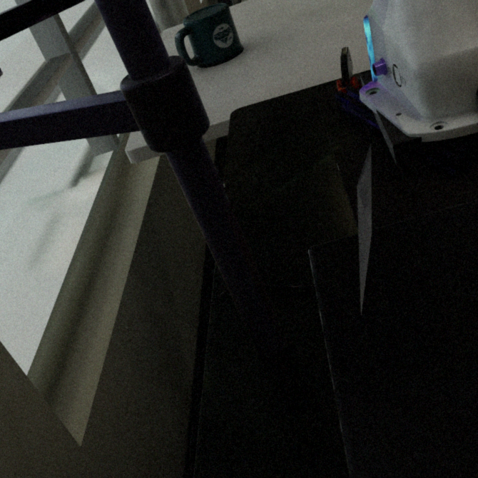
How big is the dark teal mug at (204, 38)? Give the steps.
True size ≈ 12.8 cm
Edge pixels: (176, 49), (235, 27)
Size in the image = √((235 − 176)² + (49 − 27)²) = 63 px
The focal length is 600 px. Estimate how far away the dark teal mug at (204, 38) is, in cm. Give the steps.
Distance = focal length × true size ÷ size in the image = 600 × 12.8 ÷ 63 = 121.9 cm
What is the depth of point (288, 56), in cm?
111.7
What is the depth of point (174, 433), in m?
1.31
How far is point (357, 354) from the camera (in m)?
0.34
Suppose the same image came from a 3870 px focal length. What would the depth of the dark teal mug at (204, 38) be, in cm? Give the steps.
Distance = focal length × true size ÷ size in the image = 3870 × 12.8 ÷ 63 = 786.3 cm
